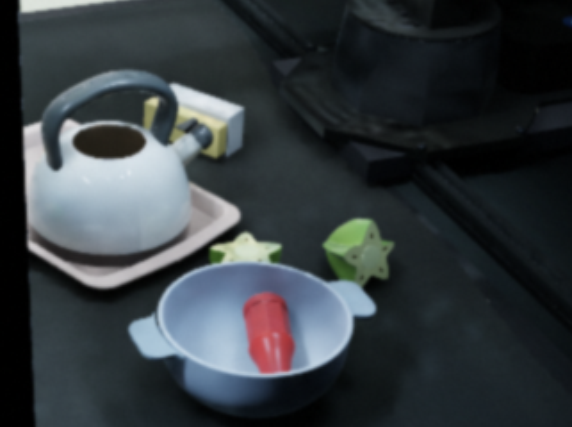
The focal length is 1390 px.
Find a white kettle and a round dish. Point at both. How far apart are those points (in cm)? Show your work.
White kettle: at (116, 210), depth ≈ 96.6 cm
Round dish: at (214, 335), depth ≈ 90.5 cm
Difference in the image plane ≈ 10.6 cm
Depth difference = 96.6 − 90.5 = 6.1 cm
Straight-line distance = √(difference in the image plane² + depth difference²) = √(10.6² + 6.1²) = 12.2 cm
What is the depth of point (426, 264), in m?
0.998
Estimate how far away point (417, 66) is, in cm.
108.1
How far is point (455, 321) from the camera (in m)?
0.942
